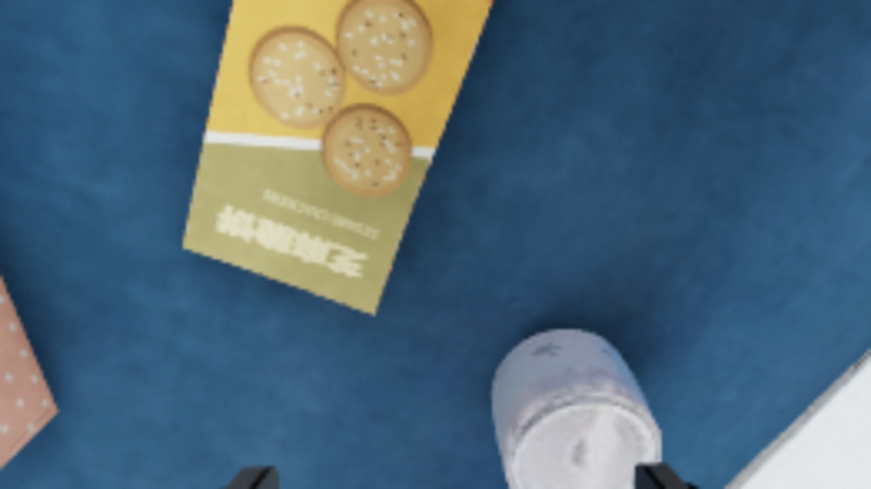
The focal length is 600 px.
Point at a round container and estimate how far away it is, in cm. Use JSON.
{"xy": [583, 457], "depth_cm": 26.8}
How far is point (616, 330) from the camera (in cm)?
31.3
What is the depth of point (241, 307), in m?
0.29
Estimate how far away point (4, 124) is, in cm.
25.0
